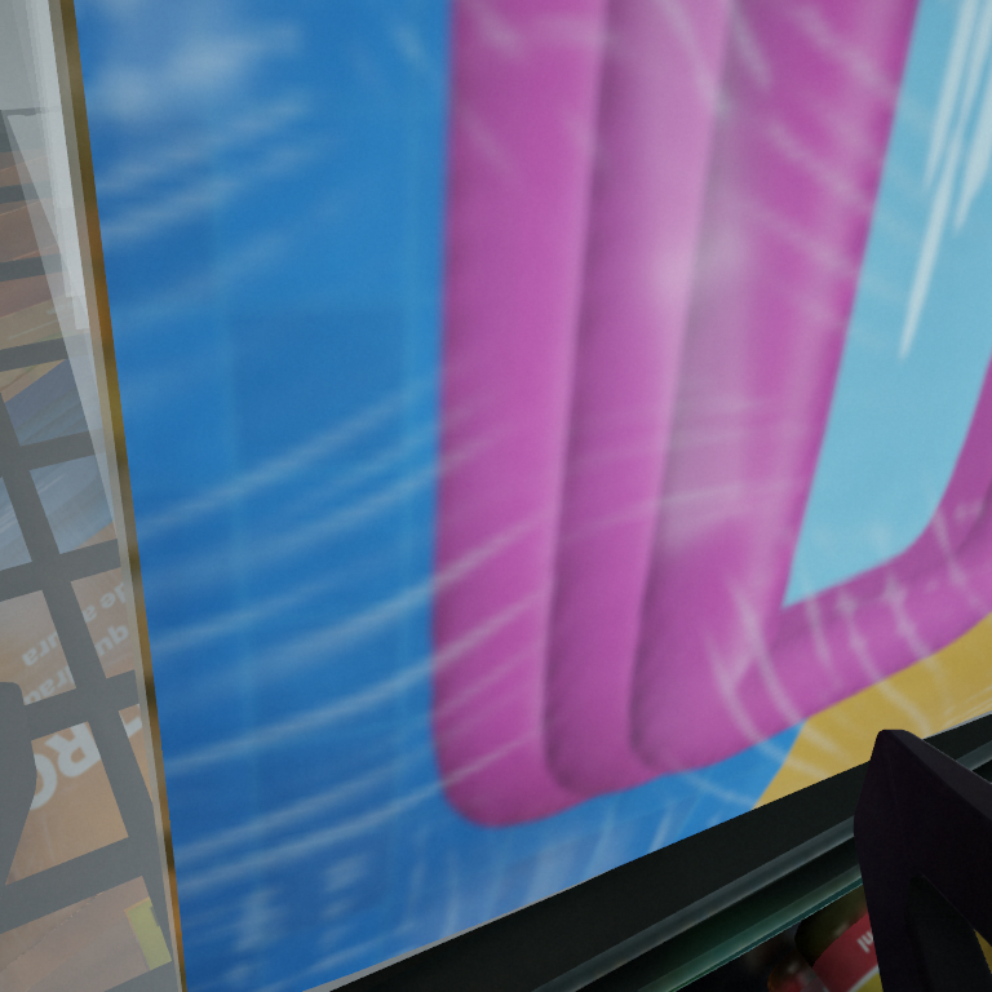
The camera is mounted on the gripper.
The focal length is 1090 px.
Query: For pointing straight at pixel (779, 48), is the needed shift up or down in the camera frame?
Result: up
Query: how much the gripper must go left-right, up-down and front-back for touching pixel (952, 313), in mm? Digits only. Use signs: + is right and down and forward.
Result: (55, -40, 27)
Query: Along the approach axis only, how far from the fingertips to pixel (890, 655), in mm? Digits only.
Result: 34
